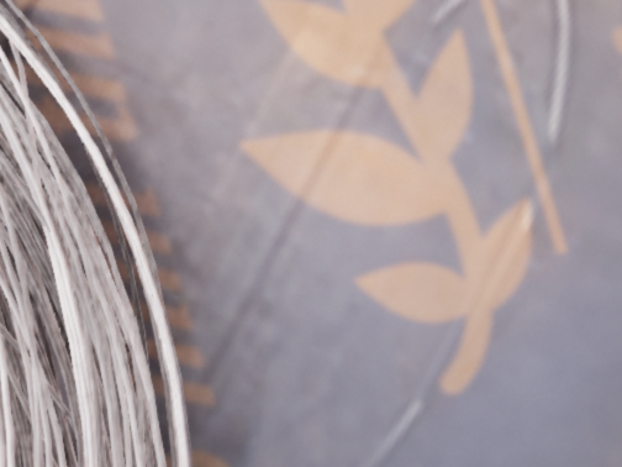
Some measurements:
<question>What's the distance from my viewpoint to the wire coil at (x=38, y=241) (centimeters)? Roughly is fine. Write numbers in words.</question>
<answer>twenty-four centimetres</answer>
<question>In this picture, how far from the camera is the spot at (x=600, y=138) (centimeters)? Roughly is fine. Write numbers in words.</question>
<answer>twenty-eight centimetres</answer>
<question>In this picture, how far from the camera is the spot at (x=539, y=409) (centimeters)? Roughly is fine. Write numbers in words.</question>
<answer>twenty-eight centimetres</answer>
